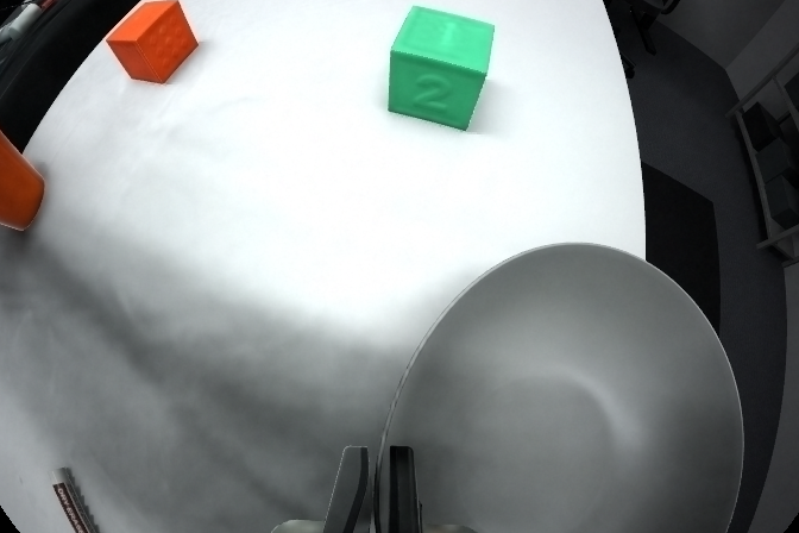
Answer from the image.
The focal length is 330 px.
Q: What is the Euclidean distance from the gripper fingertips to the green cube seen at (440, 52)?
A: I estimate 18.9 cm.
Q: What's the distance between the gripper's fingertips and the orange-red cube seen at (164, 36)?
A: Close to 32.0 cm.
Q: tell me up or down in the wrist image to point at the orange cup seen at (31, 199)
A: Go up to aim at the orange cup seen at (31, 199).
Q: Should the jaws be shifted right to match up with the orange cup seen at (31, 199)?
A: No.
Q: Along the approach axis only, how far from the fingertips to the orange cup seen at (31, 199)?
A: 8.6 cm in the pointing direction.
